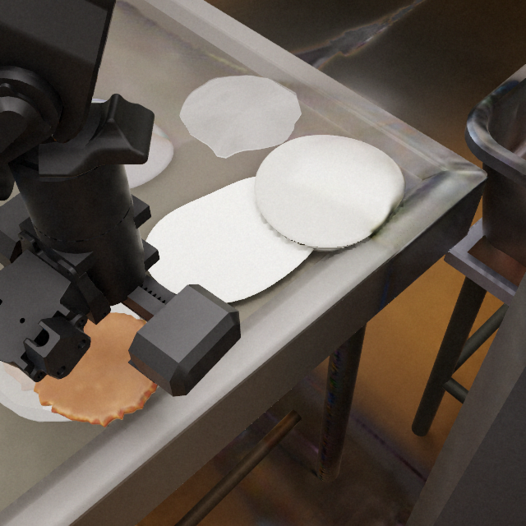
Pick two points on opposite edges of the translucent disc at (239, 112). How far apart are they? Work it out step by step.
Physical size ≈ 12.9 cm
Endpoints: (186, 126), (297, 98)
Size in pixels = √((297 − 186)² + (126 − 98)²) = 114 px
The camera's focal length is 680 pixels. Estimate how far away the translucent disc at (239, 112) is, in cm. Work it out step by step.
Distance = focal length × physical size / size in pixels = 680 × 12.9 / 114 = 76.9 cm
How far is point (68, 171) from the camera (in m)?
0.331
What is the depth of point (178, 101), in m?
0.774
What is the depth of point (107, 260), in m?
0.388
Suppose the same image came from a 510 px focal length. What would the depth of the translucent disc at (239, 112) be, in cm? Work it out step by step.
Distance = focal length × physical size / size in pixels = 510 × 12.9 / 114 = 57.7 cm
